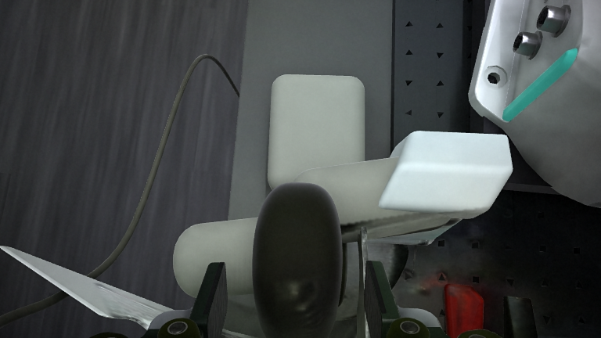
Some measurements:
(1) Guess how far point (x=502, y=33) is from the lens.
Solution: roughly 31.3 cm
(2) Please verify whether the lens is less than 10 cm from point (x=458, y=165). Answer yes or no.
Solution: no
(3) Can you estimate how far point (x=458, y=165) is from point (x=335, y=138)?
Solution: roughly 10.6 cm
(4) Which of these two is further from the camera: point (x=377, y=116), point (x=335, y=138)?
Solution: point (x=377, y=116)
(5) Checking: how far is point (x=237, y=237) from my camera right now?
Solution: roughly 20.2 cm
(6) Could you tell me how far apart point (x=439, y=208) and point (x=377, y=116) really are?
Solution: roughly 14.8 cm
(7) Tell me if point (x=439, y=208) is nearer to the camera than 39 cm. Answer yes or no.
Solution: yes
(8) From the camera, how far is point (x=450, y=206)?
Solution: roughly 23.3 cm
